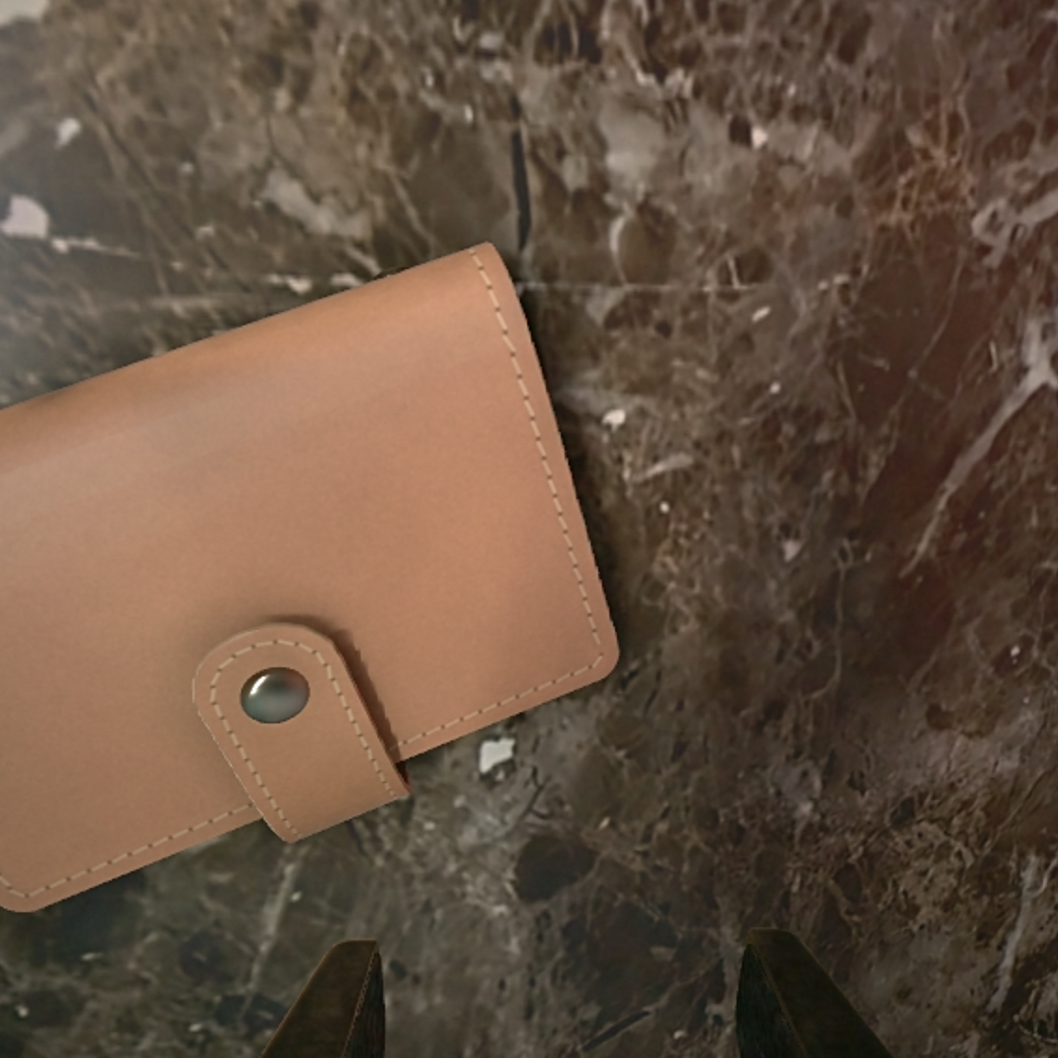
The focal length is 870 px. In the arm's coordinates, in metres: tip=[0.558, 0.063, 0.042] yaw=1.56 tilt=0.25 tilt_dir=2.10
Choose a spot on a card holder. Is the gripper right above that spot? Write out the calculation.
Card holder: pixel (275, 602)
Going straight down, the gripper lands at: (459, 702)
Error right in the image: about -0.028 m
Error up in the image: about 0.028 m
Image right, in the arm's axes = (cos(yaw), sin(yaw)) = (cos(1.56), sin(1.56)) = (0.011, 1.000)
Image up, in the arm's axes = (-sin(yaw), cos(yaw)) = (-1.000, 0.011)
Move = error right * image right + error up * image up = -0.028 * (0.011, 1.000) + 0.028 * (-1.000, 0.011) = (-0.028, -0.028) m
Target = tip + move = (0.558, 0.063) + (-0.028, -0.028) = (0.530, 0.035) m
Length of the move = sqrt((-0.028)^2 + (-0.028)^2) = 0.040 m
Lined up (within 0.02 m)? 0.040 >= 0.02, so no
